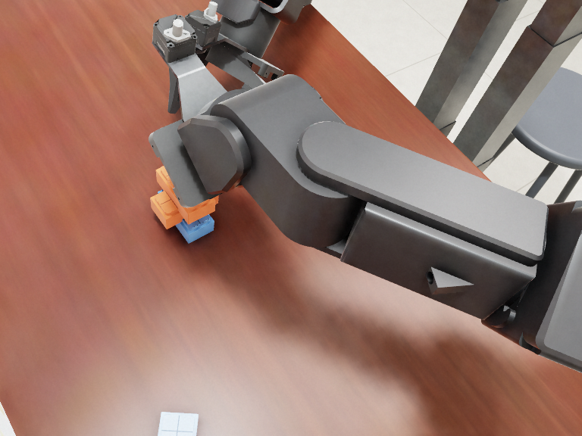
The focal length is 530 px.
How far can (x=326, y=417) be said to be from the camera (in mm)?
493

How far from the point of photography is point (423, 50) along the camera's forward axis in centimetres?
200.5

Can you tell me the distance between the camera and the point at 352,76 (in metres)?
0.753

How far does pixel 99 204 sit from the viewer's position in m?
0.577

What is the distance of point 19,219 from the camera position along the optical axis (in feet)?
1.812

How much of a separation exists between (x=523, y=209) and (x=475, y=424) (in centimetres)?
29.5

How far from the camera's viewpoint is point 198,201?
0.419 metres

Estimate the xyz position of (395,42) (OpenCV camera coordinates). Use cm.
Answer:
(39.6, -66.2, 200.2)

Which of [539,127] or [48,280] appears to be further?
[539,127]

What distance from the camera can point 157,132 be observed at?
1.327ft

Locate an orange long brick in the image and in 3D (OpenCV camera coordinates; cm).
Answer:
(164, 200), at (-13.0, -1.8, 54.2)

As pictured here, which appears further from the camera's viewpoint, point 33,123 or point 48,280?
point 33,123

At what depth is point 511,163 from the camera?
69.04 inches

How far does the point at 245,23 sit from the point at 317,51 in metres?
0.250

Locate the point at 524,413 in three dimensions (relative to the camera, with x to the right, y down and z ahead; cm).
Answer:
(23.1, 19.4, 52.5)

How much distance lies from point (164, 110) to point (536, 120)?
88.8 cm

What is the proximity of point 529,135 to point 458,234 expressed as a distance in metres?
0.986

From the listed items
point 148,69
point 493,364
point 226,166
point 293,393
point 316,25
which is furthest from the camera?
point 316,25
